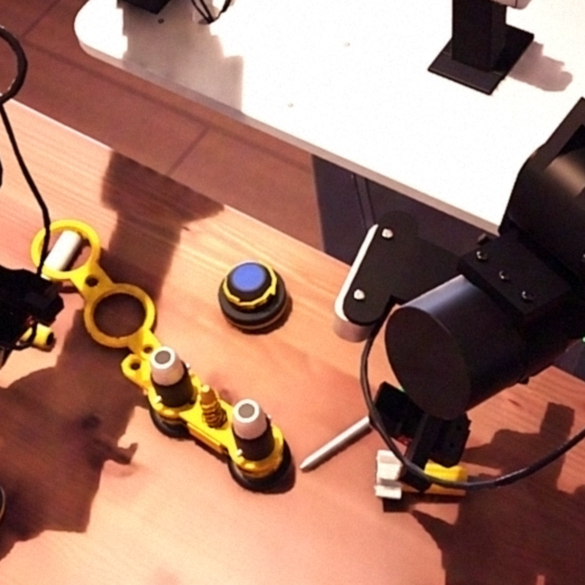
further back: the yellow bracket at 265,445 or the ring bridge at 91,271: The ring bridge.
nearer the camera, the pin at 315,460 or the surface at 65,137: The pin at 315,460.
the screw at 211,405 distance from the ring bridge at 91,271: 187 millimetres.
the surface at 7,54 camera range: 2234 millimetres.
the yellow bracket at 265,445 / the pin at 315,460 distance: 52 millimetres.
